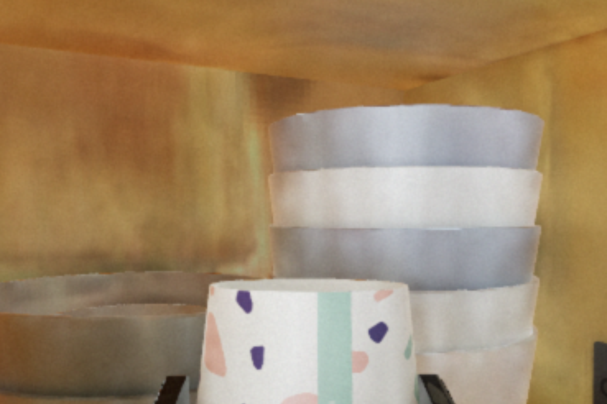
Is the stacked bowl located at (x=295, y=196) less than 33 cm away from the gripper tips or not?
yep
